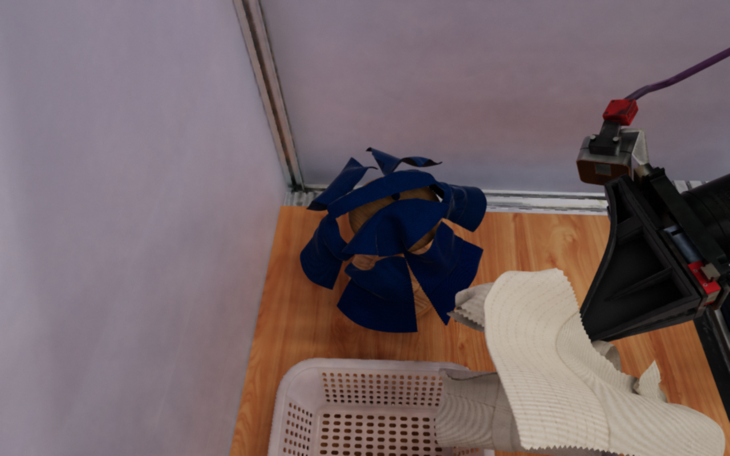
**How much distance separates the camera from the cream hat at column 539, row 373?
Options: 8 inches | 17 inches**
8 inches

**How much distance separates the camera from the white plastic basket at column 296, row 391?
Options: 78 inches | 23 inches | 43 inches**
23 inches

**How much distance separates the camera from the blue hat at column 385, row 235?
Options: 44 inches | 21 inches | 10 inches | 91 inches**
21 inches

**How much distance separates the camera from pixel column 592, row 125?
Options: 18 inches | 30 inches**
30 inches

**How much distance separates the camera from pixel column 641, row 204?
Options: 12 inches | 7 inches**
12 inches

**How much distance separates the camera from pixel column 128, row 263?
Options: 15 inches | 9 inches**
15 inches

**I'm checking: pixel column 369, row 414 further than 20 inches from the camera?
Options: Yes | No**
Yes

